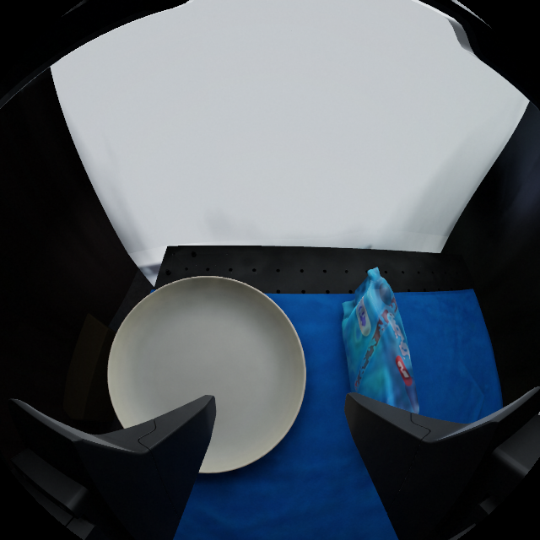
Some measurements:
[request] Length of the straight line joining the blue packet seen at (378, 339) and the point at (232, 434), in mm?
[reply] around 158 mm
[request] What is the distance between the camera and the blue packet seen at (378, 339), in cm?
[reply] around 16.2 cm
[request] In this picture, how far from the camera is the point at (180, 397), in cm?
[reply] around 19.0 cm
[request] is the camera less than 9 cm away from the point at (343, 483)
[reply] nope
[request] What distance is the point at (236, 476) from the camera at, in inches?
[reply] around 5.9 in
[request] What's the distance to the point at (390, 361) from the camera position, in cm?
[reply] around 14.6 cm
